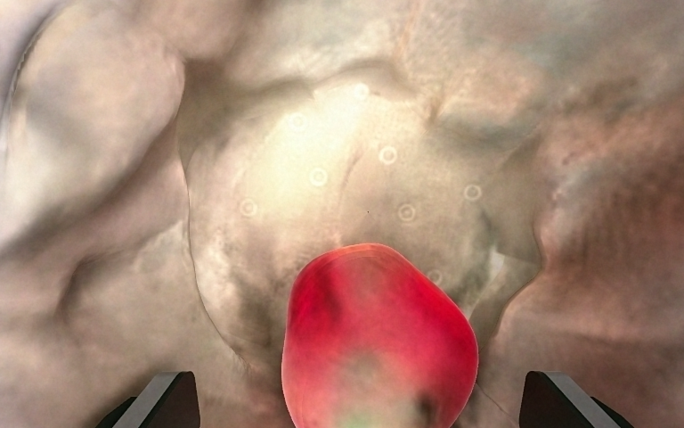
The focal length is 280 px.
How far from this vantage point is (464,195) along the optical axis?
0.15 m

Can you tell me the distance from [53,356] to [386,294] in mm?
90

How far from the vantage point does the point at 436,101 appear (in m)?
0.12

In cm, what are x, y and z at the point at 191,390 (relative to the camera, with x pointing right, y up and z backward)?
(-3.8, -4.4, -7.1)

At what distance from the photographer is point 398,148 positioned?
14.2cm

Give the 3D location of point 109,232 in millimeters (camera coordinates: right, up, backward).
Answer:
(-63, -5, -77)

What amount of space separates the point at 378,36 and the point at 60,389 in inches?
5.65

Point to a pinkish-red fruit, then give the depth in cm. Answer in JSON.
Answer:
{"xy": [387, 353], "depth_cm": 9.3}

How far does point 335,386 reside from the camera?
0.08 meters

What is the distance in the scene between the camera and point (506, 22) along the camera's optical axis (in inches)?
3.88

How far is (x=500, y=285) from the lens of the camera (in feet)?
0.47

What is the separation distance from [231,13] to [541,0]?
0.09 m

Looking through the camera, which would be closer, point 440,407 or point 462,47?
point 440,407

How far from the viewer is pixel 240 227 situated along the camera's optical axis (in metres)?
0.14

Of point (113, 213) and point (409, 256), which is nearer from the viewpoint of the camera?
point (113, 213)

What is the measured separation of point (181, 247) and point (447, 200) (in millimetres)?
123

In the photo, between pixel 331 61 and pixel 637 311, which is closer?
pixel 637 311

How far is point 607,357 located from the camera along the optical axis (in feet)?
0.28
